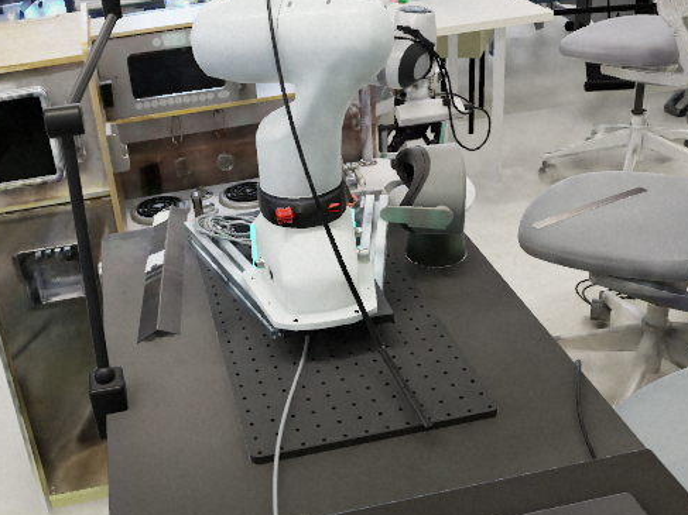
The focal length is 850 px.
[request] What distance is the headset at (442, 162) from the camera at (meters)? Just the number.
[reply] 1.29
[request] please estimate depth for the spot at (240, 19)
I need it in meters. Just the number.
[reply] 1.02
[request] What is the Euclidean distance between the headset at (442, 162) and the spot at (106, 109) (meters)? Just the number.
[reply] 0.77
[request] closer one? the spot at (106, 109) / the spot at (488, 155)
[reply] spot at (106, 109)
